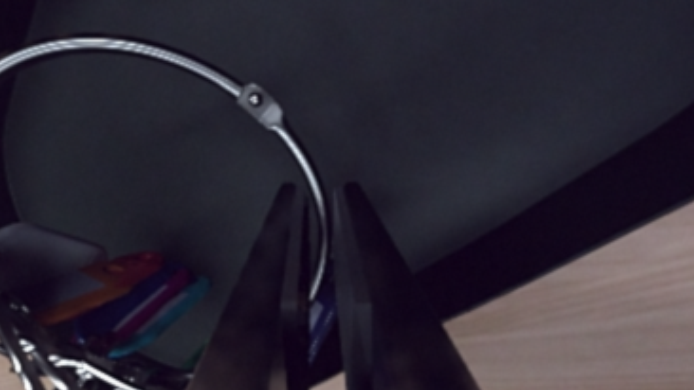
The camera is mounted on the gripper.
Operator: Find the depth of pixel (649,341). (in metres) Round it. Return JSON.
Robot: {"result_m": 0.11}
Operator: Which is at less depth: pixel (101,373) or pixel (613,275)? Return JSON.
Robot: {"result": "pixel (101,373)"}
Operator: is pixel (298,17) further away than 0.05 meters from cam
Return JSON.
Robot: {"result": true}
